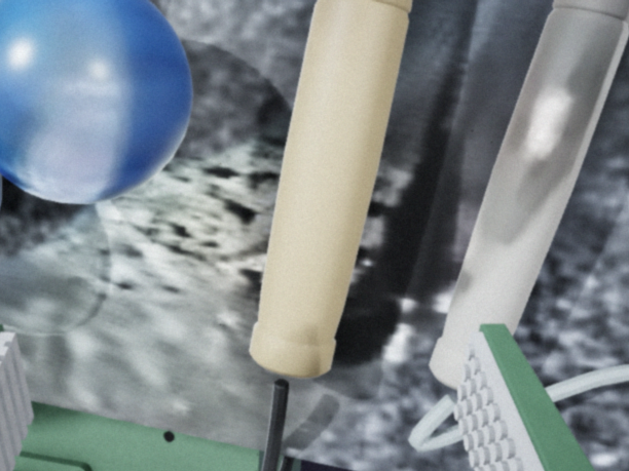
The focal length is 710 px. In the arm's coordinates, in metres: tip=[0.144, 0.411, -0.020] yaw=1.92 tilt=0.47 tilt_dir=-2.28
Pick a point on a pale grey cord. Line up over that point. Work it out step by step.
Pale grey cord: pixel (622, 377)
Spot straight below the gripper: (292, 288)
Error right in the image ≈ 0.094 m
Error up in the image ≈ -0.027 m
Image right, in the arm's axes = (cos(yaw), sin(yaw)) = (cos(1.92), sin(1.92)) = (-0.342, 0.940)
Image up, in the arm's axes = (-sin(yaw), cos(yaw)) = (-0.940, -0.342)
Move = error right × image right + error up × image up = 0.094 × (-0.342, 0.940) + (-0.027) × (-0.940, -0.342) = (-0.007, 0.098) m
Goal = tip + move = (0.144, 0.411) + (-0.007, 0.098) = (0.137, 0.509) m
Distance to move = √((-0.007)² + 0.098²) = 0.098 m
Lined up to begin with (within 0.02 m)? 0.098 ≥ 0.02, so no
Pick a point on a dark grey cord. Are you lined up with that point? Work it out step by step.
Dark grey cord: pixel (278, 427)
Spot straight below the gripper: (292, 288)
Error right in the image ≈ -0.008 m
Error up in the image ≈ -0.047 m
Image right, in the arm's axes = (cos(yaw), sin(yaw)) = (cos(1.92), sin(1.92)) = (-0.342, 0.940)
Image up, in the arm's axes = (-sin(yaw), cos(yaw)) = (-0.940, -0.342)
Move = error right × image right + error up × image up = -0.008 × (-0.342, 0.940) + (-0.047) × (-0.940, -0.342) = (0.047, 0.009) m
Goal = tip + move = (0.144, 0.411) + (0.047, 0.009) = (0.191, 0.420) m
Distance to move = √(0.047² + 0.009²) = 0.048 m
Lined up (within 0.02 m)? 0.048 ≥ 0.02, so no
